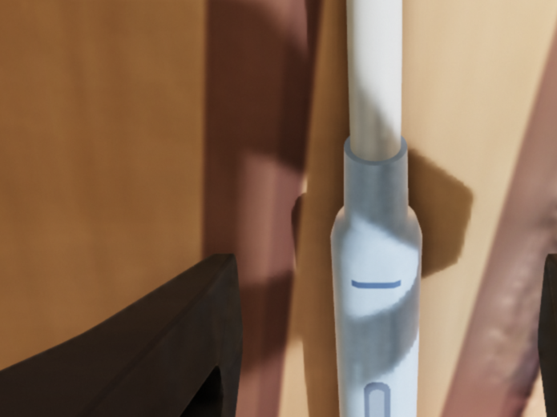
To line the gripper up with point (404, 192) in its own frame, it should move 0.2 cm to the right and 1.2 cm up.
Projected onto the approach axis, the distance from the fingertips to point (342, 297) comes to 0.6 cm.
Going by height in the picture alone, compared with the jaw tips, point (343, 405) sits lower.
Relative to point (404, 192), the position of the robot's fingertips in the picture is lower.
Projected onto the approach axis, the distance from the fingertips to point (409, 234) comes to 0.5 cm.
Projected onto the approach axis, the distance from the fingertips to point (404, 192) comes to 0.5 cm.
